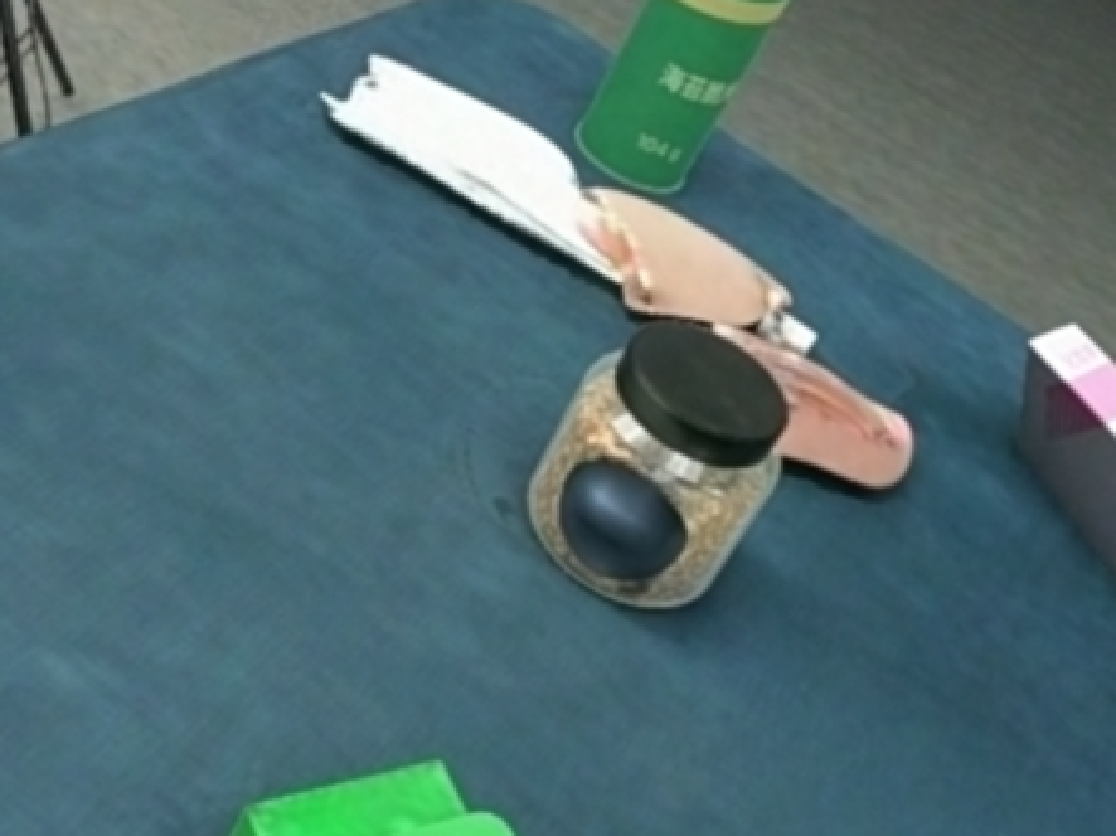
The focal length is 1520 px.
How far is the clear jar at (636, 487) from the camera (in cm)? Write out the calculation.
Real size ≈ 8.0 cm
Endpoints: (553, 438), (735, 546)
Size in pixels = √((735 - 553)² + (546 - 438)²) = 212 px
Distance from the camera = focal length · real size / size in pixels = 1520 · 8.0 / 212 = 57.4 cm
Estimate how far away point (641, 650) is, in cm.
56.5
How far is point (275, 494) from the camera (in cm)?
54.5
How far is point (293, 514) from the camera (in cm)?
54.1
